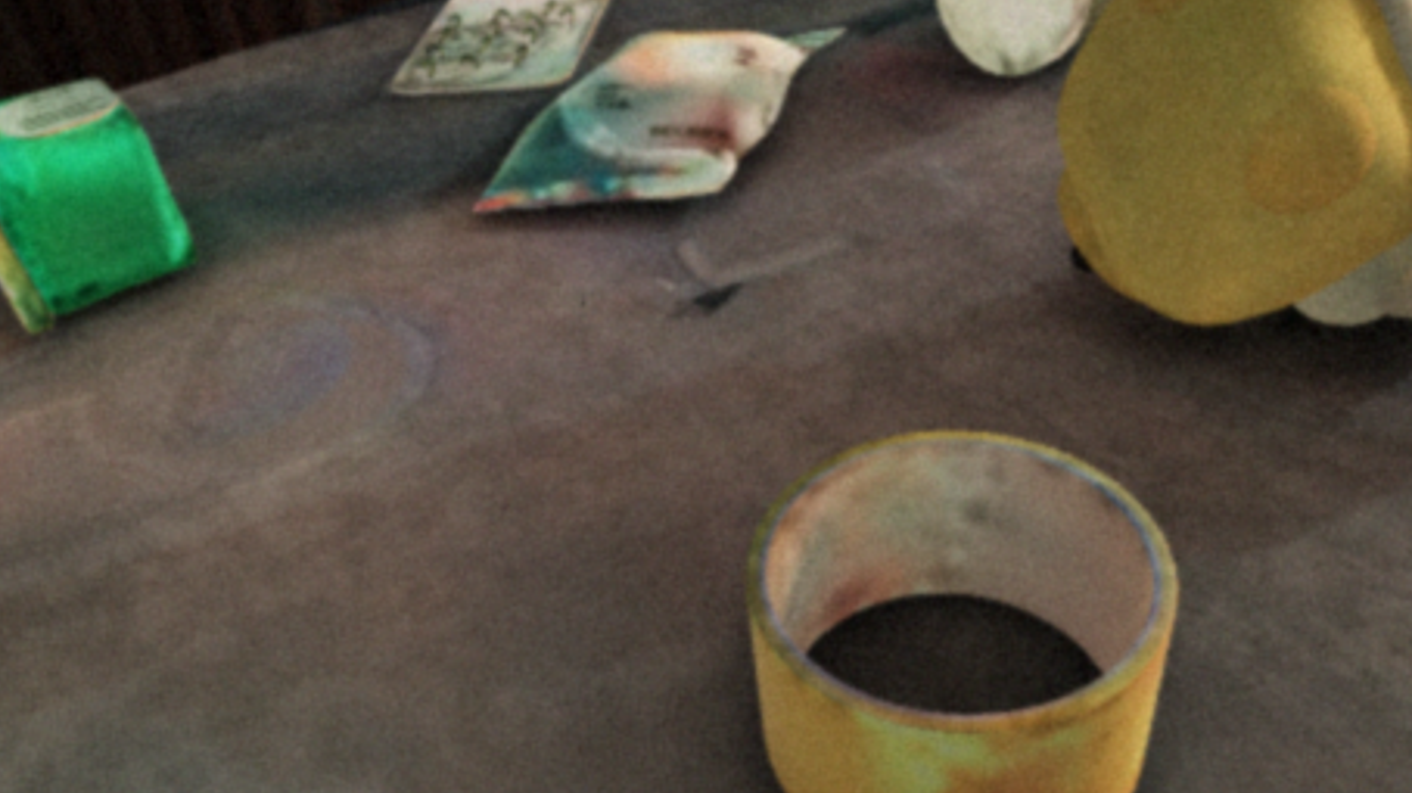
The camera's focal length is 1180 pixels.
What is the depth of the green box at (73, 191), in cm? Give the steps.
Physical size ≈ 8.4 cm
Edge pixels: (29, 93), (119, 292)
Size in the image = √((119 - 29)² + (292 - 93)²) = 218 px
Distance from the camera = focal length · physical size / size in the image = 1180 · 8.4 / 218 = 45.5 cm
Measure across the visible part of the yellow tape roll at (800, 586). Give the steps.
Physical size ≈ 7.7 cm
Edge pixels: (755, 657), (1165, 657)
Size in the image = 1165 - 755 = 410 px
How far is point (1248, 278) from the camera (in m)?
0.31
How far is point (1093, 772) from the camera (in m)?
0.23
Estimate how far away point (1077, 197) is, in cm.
35.9
